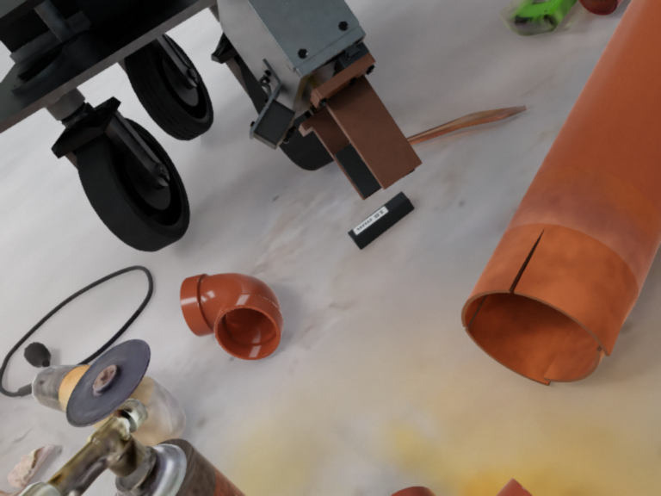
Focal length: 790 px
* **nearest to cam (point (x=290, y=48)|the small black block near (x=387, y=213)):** point (x=290, y=48)
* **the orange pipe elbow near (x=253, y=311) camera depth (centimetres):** 89.3
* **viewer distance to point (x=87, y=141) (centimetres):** 99.2
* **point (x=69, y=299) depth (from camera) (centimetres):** 117.7
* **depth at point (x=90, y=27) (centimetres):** 100.9
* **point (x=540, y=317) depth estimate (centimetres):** 63.9
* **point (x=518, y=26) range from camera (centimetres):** 99.9
